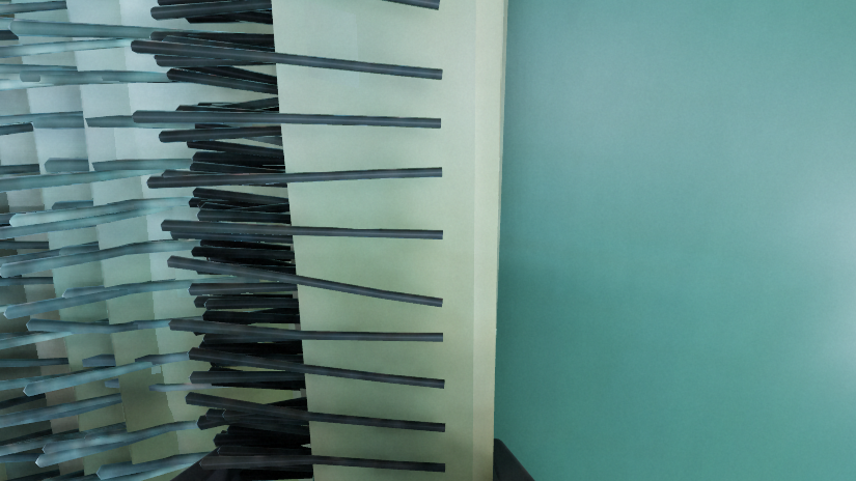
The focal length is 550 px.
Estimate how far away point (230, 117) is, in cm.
7.7
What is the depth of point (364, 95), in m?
0.078
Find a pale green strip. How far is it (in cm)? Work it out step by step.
Pixel: (410, 46)
Opposite edges: (146, 183), (497, 183)
Apparent span = 497 - 146 = 351 px
Actual span: about 5.1 cm
Depth = focal length * actual span / apparent span = 550 * 5.1 / 351 = 8.0 cm
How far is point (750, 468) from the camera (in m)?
0.132
